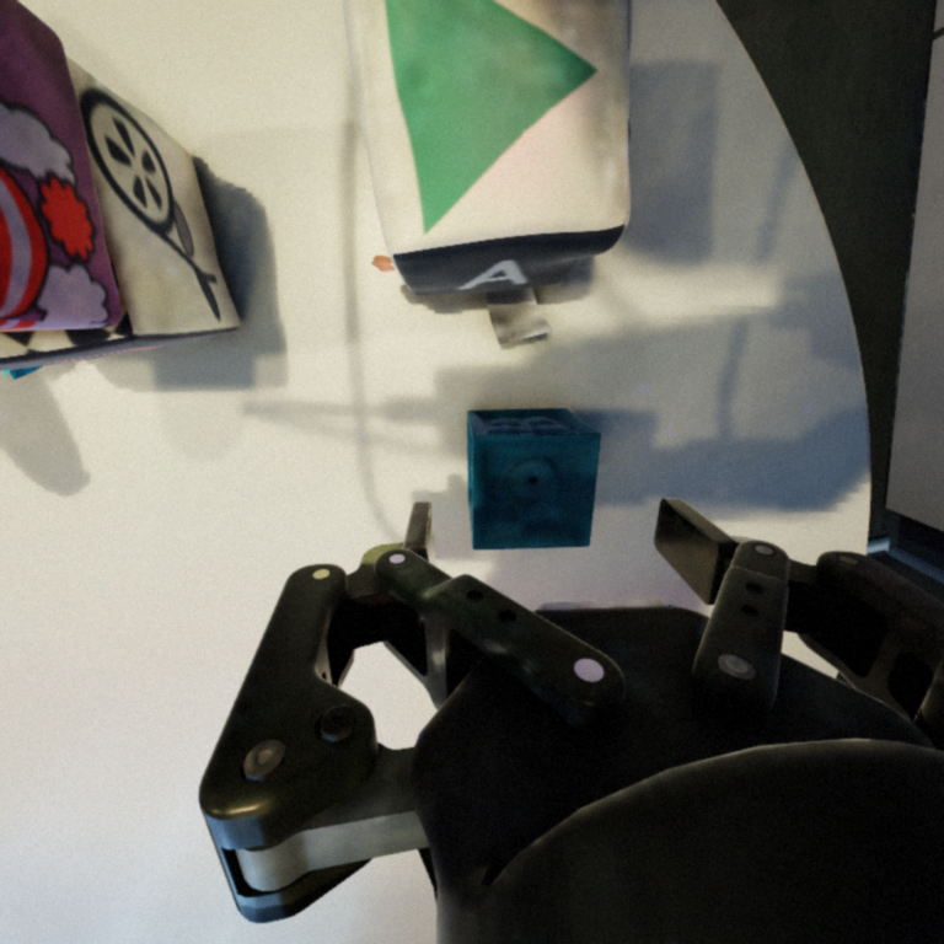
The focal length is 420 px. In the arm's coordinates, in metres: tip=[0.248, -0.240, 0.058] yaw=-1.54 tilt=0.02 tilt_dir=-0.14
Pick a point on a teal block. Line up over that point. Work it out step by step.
Teal block: at (538, 468)
Where the gripper would land: (533, 494)
Offset right in the picture: about 0.001 m
Offset up in the picture: about 0.012 m
Picture right, in the arm's axes = (cos(yaw), sin(yaw)) = (cos(-1.54), sin(-1.54)) = (0.031, -1.000)
Picture up, in the arm's axes = (-sin(yaw), cos(yaw)) = (1.000, 0.031)
Move = offset right * picture right + offset up * picture up = 0.001 * (0.031, -1.000) + 0.012 * (1.000, 0.031) = (0.012, -0.001) m
Target = tip + move = (0.248, -0.240) + (0.012, -0.001) = (0.260, -0.241) m
Length of the move = sqrt(0.012^2 + (-0.001)^2) = 0.012 m
Lined up before the move (within 0.02 m)? 0.012 < 0.02, so yes
